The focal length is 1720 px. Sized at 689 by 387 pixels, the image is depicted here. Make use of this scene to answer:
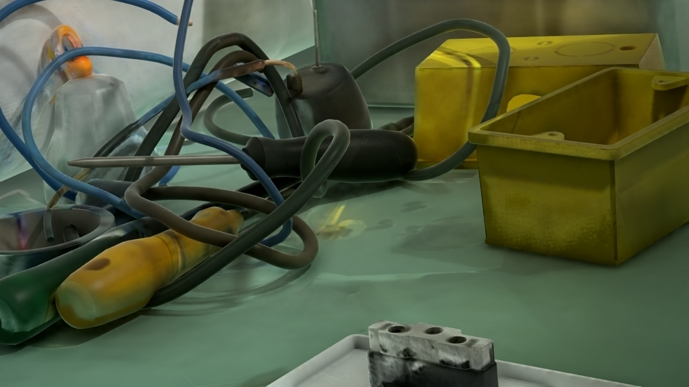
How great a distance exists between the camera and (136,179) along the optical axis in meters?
0.737

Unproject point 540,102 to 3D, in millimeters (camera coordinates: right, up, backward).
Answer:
(77, 36, -679)

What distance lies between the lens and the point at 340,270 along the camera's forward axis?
0.652 meters

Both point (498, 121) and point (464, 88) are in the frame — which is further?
point (464, 88)

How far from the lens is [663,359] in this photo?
545mm

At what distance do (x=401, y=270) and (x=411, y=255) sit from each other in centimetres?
1.6

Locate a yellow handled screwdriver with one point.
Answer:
(150,266)

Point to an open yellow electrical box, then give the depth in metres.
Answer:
(611, 175), 0.616 metres

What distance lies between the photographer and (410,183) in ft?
2.455

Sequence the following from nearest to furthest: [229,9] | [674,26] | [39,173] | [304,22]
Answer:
[39,173]
[674,26]
[229,9]
[304,22]

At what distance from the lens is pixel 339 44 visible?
864 mm

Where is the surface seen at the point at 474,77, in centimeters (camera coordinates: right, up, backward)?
(5.7, 5.1, -75.1)

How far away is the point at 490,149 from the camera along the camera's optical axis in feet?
2.120

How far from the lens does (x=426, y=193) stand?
0.733 m

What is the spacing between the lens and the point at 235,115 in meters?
0.889

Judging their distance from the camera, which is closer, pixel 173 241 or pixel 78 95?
pixel 173 241

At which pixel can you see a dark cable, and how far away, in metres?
(486,31), 0.758 metres

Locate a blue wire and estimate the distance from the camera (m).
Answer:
[244, 159], 0.641 m

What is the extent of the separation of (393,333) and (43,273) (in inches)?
6.42

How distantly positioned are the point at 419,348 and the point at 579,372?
0.066 metres

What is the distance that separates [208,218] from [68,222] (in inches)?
2.68
